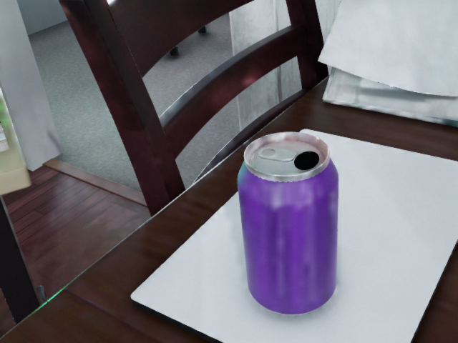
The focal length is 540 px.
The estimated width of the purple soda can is 6.3 centimeters.
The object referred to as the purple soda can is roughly 12.6 centimeters long.
